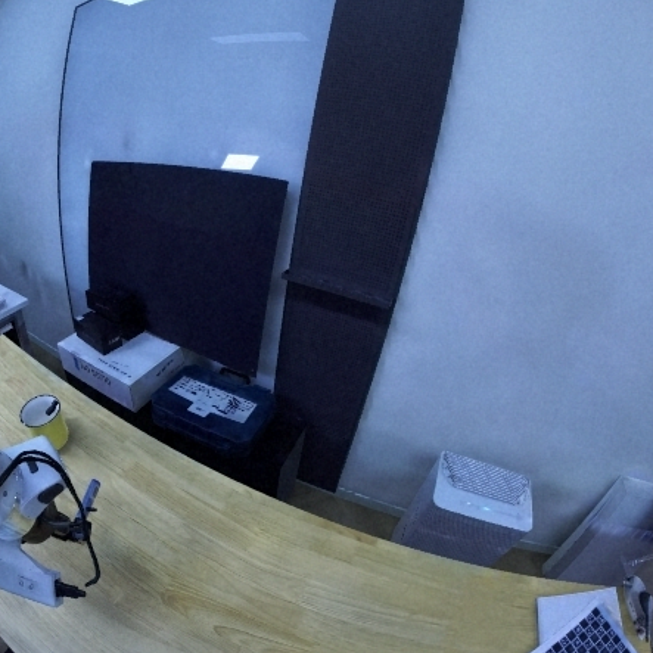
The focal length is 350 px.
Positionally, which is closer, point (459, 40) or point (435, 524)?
point (459, 40)

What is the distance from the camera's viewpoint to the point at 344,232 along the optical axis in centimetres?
90.5

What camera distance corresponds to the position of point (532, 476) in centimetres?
103.2

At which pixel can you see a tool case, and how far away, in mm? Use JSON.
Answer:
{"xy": [186, 395], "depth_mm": 1075}

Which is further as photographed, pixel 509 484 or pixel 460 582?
pixel 509 484

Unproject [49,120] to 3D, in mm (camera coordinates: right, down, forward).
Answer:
(-1249, -965, 1060)

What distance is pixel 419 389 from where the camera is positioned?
1.043m

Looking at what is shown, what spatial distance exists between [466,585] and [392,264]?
2.472 ft

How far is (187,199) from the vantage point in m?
0.979

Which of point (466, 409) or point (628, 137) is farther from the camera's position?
point (466, 409)

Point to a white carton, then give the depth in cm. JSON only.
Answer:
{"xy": [143, 369], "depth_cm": 103.2}

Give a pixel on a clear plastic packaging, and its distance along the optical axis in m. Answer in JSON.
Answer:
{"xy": [640, 568], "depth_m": 0.410}

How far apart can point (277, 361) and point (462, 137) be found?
0.865m

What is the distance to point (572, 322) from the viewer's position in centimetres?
80.1

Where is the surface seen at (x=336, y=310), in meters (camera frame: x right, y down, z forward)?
(0.029, -0.046, 1.006)

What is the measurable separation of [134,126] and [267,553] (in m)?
1.287

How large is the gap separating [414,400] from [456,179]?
660mm

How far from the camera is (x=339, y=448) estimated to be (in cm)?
123.0

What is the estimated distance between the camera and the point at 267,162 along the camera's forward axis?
0.888 metres

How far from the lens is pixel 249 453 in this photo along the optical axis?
3.350ft
